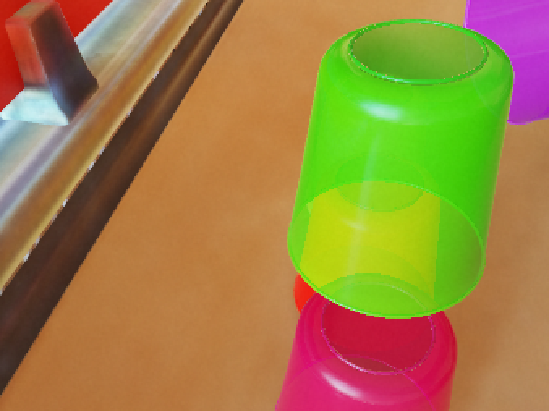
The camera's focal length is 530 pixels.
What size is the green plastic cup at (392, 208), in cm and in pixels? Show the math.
Actual size ≈ 10.2 cm
Opposite edges: (375, 316), (422, 19)
Size in the image = √((422 - 375)² + (316 - 19)²) = 301 px
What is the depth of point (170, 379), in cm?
27.5
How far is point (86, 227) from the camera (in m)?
0.42
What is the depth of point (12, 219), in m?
0.30
